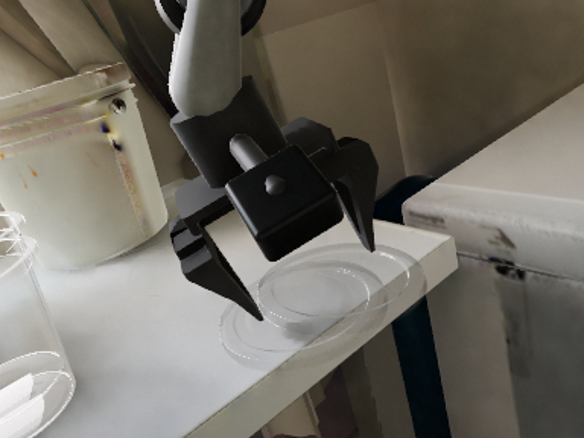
Checking: how far is the clear plastic lid seen at 301,286 from my camera right now? Reply in plain English.
Answer:
The depth of the clear plastic lid seen at 301,286 is 367 mm.
Estimate the camera's range to the surface at 575,390. Reply in plain English.
Answer:
The surface at 575,390 has a depth from the camera of 444 mm.
Which is the closer of the two, the surface at 192,199 or the surface at 432,66? Reply in plain English.
Answer:
Of the surface at 432,66 and the surface at 192,199, the one nearer the lens is the surface at 192,199.
Depth reading at the surface at 75,257? Reply in plain English.
Answer:
The surface at 75,257 lies at roughly 550 mm from the camera.
From the surface at 450,280, how far is the clear plastic lid seen at 301,286? Reply in plain English.
Answer:
The estimated distance from the clear plastic lid seen at 301,286 to the surface at 450,280 is 204 mm.
